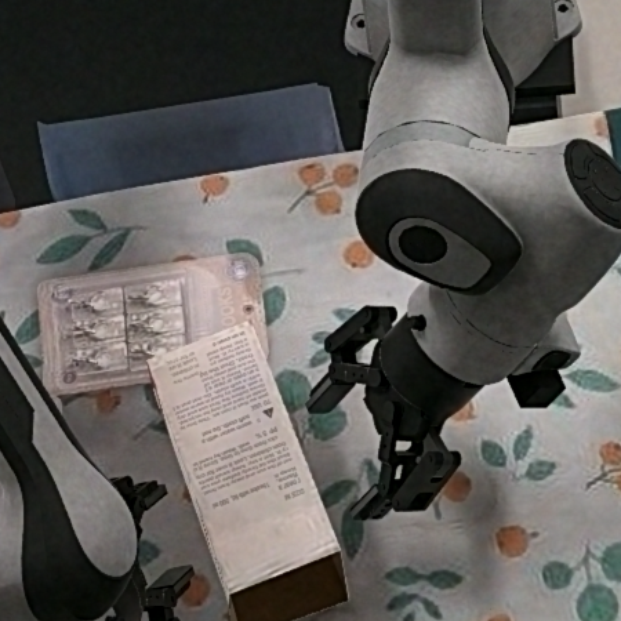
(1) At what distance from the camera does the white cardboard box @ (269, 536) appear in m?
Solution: 2.20 m.
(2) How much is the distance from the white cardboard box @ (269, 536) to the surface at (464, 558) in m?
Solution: 0.16 m.
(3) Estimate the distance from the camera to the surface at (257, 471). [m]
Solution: 2.23 m.
